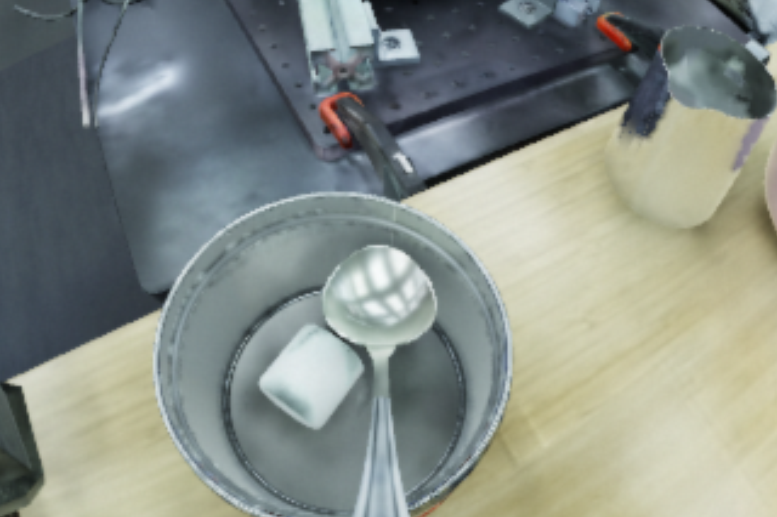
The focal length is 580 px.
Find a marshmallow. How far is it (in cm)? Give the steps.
Position in the image: (297, 372)
Endpoints: (282, 352), (342, 397)
Span in pixels = sqrt((342 - 282)^2 + (397 - 352)^2) = 75 px
Real span ≈ 2.8 cm
Depth = focal length * real span / span in pixels = 580 * 2.8 / 75 = 21.7 cm
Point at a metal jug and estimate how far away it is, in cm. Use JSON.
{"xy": [715, 81], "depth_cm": 27.9}
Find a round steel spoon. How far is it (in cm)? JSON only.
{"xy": [365, 299], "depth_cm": 20.9}
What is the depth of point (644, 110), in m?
0.26
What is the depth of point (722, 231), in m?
0.29
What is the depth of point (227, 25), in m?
0.46
